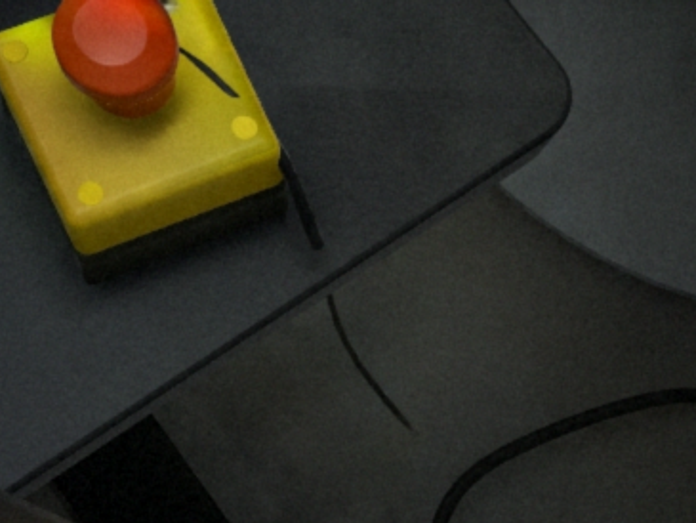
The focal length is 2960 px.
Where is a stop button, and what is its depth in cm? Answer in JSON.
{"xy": [128, 182], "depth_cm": 93.4}
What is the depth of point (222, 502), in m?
1.739
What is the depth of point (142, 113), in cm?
93.8
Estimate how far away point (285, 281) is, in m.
0.979
